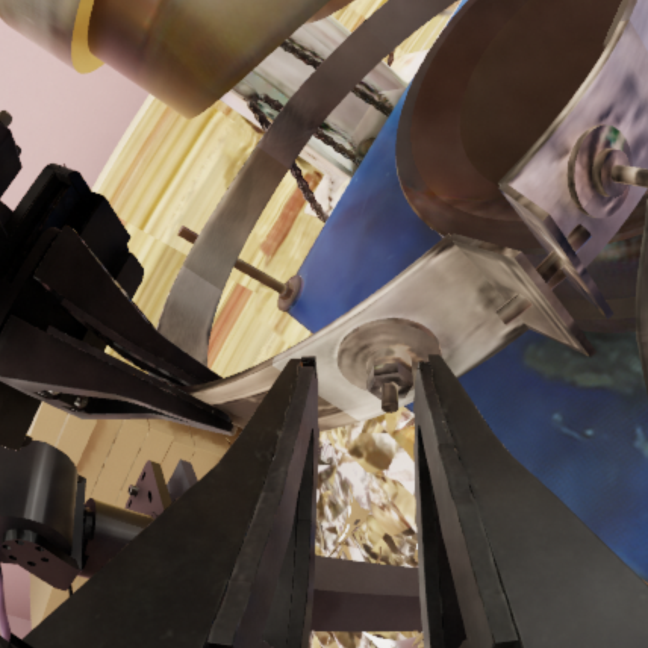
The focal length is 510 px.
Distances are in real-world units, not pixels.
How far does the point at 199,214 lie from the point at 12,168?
1300 mm

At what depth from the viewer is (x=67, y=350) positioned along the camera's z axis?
0.473ft

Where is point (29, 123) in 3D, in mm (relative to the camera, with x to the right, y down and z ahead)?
(-1043, -665, 1472)

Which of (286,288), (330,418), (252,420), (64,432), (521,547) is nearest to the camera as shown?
(521,547)

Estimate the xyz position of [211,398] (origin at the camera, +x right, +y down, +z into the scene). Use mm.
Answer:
(-34, 23, 150)

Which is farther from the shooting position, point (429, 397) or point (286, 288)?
point (286, 288)

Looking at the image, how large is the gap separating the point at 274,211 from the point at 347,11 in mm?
638

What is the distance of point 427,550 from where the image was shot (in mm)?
86

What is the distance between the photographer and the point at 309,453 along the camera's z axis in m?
0.096

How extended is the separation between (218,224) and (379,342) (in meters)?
0.256

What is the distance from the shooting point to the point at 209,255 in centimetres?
32.6

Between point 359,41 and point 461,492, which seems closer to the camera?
point 461,492

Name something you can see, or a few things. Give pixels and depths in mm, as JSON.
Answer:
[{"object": "metal band", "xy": [483, 306], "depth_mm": 104}]

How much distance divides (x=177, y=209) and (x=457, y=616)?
137.3 cm

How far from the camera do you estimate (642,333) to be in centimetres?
6.8

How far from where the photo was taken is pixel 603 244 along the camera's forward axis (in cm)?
9.9

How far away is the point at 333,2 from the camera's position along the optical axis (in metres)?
0.132

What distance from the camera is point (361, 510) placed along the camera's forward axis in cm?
144.1
